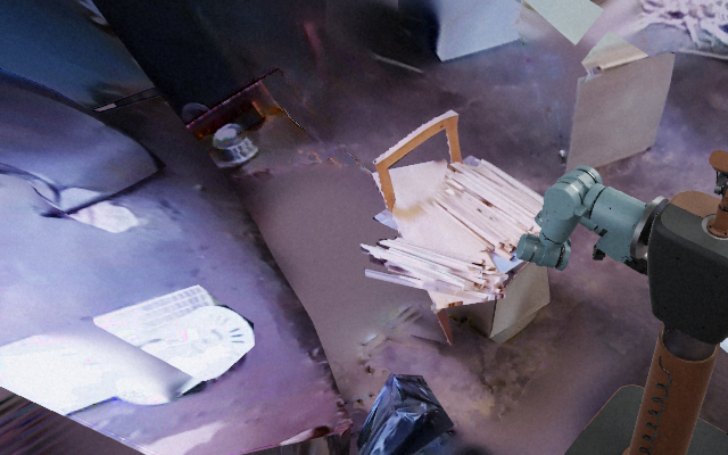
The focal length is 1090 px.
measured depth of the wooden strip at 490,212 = 373 centimetres.
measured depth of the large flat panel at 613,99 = 449 centimetres.
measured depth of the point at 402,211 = 378 centimetres.
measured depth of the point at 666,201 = 272 centimetres.
